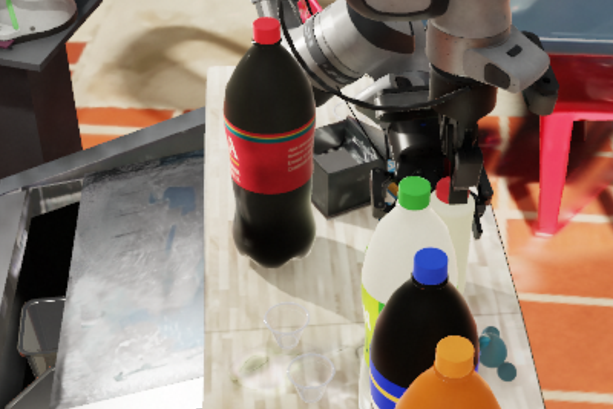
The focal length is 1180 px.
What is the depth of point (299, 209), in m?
1.432
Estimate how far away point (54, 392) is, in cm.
150.7
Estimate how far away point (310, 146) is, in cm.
139.2
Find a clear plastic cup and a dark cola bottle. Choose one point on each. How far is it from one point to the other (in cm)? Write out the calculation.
Clear plastic cup: pixel (308, 377), depth ≈ 133.1 cm
Dark cola bottle: pixel (272, 123), depth ≈ 133.0 cm
Difference across the image ≈ 29.0 cm
Depth difference = 133.1 - 133.0 = 0.1 cm
Straight-line distance = sqrt(difference across the image^2 + depth difference^2) = sqrt(29.0^2 + 0.1^2) = 29.0 cm
